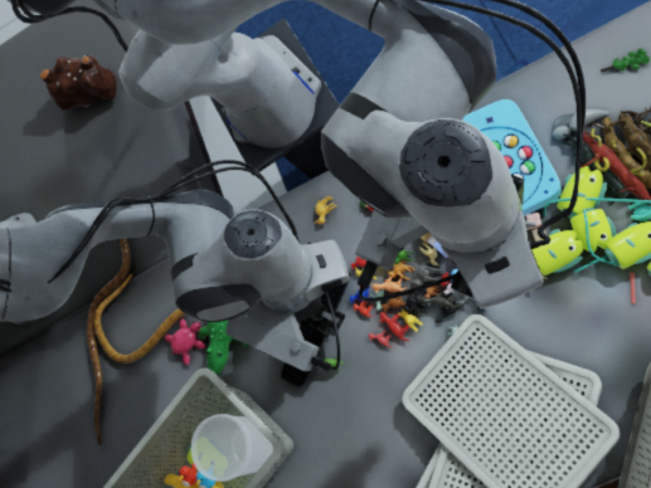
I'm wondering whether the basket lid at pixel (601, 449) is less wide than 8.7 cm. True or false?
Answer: False
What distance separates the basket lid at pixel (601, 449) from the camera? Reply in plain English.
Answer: The basket lid at pixel (601, 449) sits about 101.1 cm away.
